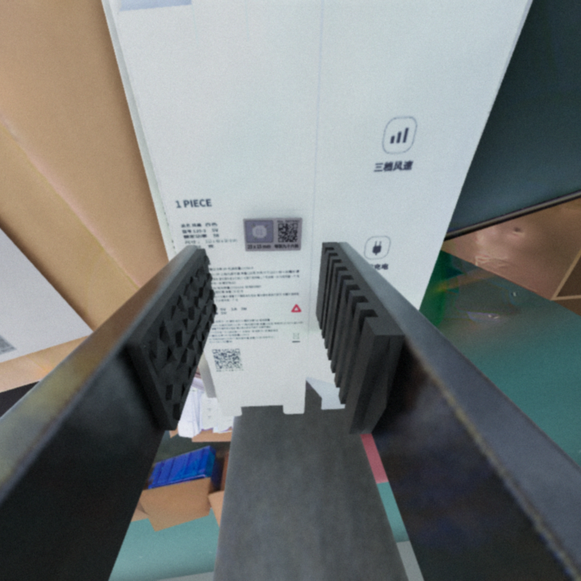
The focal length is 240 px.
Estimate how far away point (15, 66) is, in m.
0.096
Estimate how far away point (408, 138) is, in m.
0.086
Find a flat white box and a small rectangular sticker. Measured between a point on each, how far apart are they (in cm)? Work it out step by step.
Flat white box: at (156, 191), depth ≈ 10.6 cm
Small rectangular sticker: at (290, 240), depth ≈ 10.5 cm
Gap in the image plane ≈ 6.4 cm
Depth gap = 10.6 − 10.5 = 0.1 cm
Distance = √(gap in the image plane² + depth gap²) = √(6.4² + 0.1²) = 6.4 cm
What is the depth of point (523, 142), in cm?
11.4
